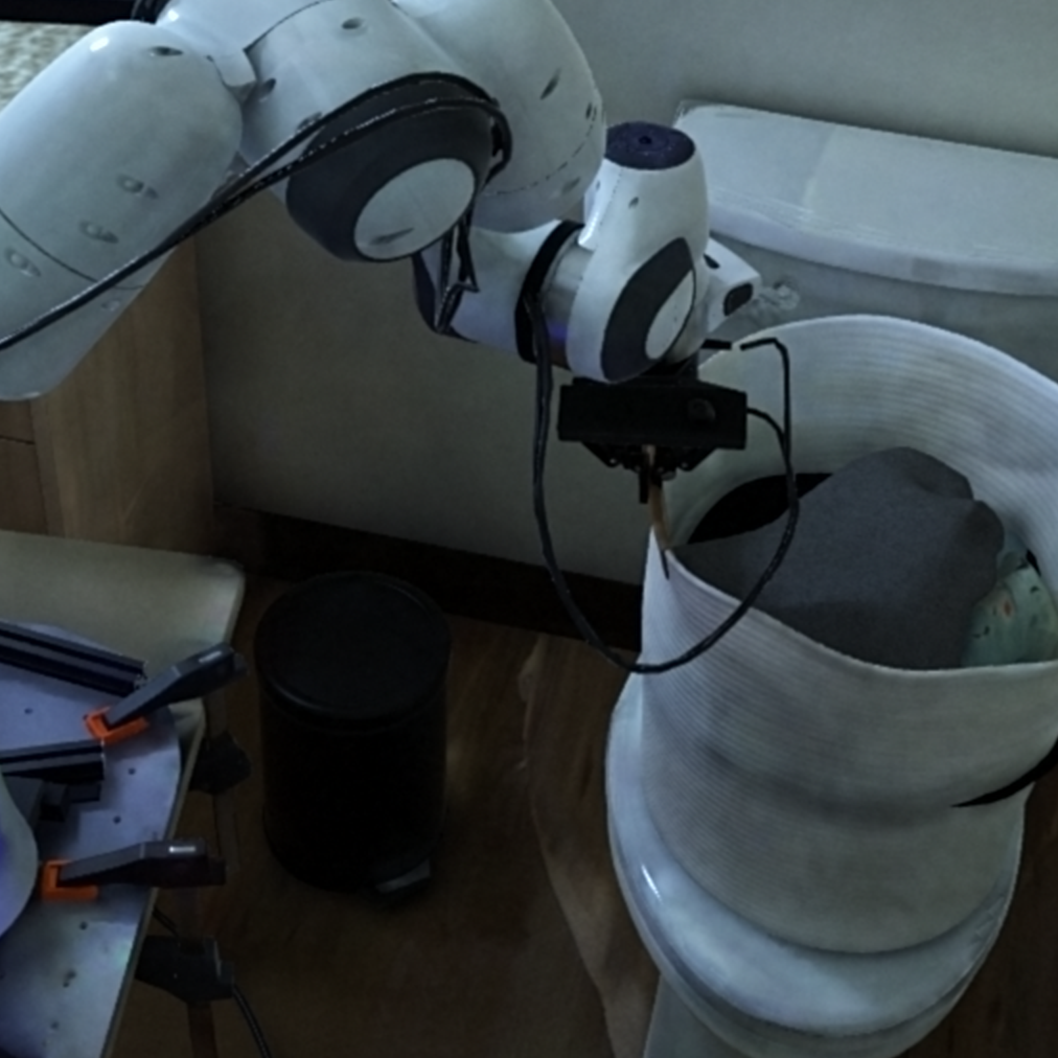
| the black pedal bin at pixel <361, 758> z-depth (m) | 2.20 |
| the black pedal bin at pixel <361, 758> breadth (m) | 0.19 |
| length of the black pedal bin at pixel <361, 758> (m) | 0.35 |
